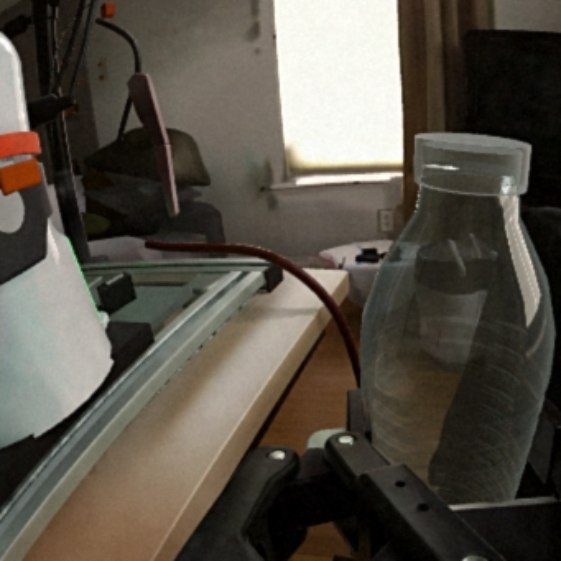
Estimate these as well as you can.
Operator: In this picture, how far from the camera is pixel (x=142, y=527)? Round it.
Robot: Approximately 21 cm
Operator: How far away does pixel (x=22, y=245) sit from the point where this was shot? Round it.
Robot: Approximately 23 cm
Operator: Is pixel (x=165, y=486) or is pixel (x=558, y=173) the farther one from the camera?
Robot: Pixel (x=558, y=173)
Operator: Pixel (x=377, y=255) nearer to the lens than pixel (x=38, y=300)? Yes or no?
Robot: No
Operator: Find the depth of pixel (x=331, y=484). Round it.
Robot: Approximately 11 cm
